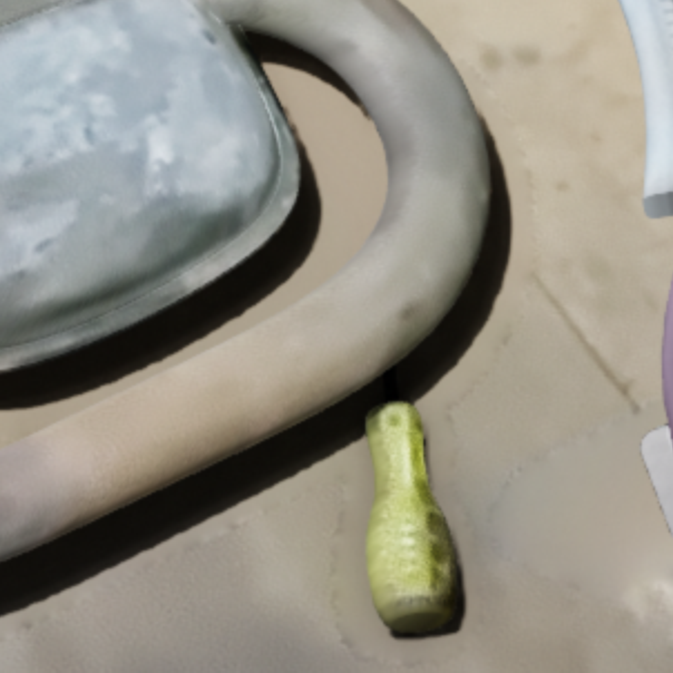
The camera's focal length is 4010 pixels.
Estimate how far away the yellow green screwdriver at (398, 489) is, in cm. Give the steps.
Actual size ~ 9.4 cm
Edge pixels: (384, 403), (422, 630)
Size in pixels = sqrt((422 - 384)**2 + (630 - 403)**2) = 230 px
Distance = focal length * actual size / size in pixels = 4010 * 9.4 / 230 = 163.9 cm
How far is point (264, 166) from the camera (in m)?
1.586
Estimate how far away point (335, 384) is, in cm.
154.3
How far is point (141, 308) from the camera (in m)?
1.573
